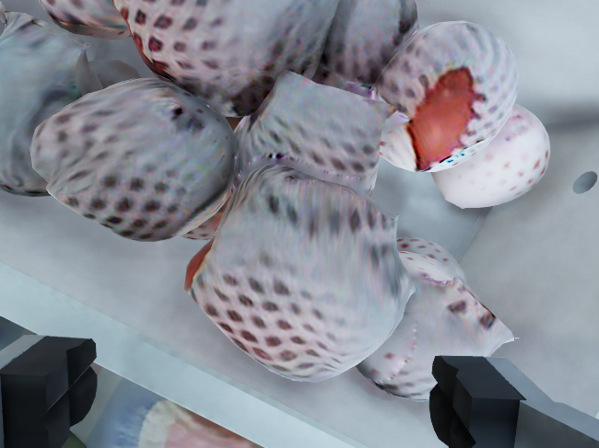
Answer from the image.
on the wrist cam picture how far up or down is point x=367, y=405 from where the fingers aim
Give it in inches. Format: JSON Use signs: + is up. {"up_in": -2.4}
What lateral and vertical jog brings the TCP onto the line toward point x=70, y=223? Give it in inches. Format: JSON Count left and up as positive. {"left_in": 4.2, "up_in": 0.6}
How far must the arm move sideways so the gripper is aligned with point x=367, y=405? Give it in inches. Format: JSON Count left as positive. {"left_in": -1.6}
